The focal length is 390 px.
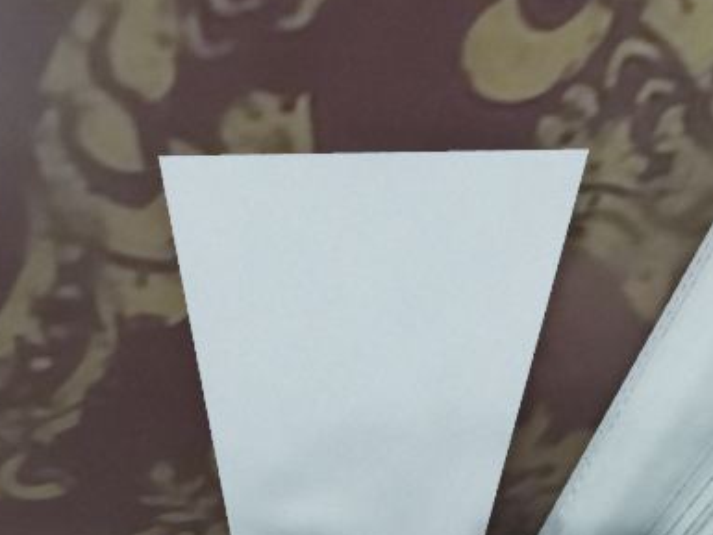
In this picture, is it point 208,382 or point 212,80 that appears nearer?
point 212,80

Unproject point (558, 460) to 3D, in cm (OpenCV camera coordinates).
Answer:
(6.3, 6.3, 12.7)

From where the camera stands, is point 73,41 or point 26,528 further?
point 26,528

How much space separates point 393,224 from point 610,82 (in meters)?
0.050

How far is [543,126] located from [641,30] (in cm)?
2.2

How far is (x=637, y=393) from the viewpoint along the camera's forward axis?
0.111m

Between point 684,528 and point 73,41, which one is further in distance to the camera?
point 684,528

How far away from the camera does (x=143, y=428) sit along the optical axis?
4.04 inches

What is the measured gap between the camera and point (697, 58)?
0.279 ft

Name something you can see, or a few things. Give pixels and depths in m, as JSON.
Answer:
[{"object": "white insert", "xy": [312, 321], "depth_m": 0.093}]

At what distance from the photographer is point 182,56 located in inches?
2.83

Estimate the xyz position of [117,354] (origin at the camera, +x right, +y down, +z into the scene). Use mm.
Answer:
(-61, 22, 93)

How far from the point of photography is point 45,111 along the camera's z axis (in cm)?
7.2

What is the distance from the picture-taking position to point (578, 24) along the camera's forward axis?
0.080 meters

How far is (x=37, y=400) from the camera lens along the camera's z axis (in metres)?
0.095

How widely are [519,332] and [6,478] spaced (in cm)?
15.2

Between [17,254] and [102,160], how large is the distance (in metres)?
0.030

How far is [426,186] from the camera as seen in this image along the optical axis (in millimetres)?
85
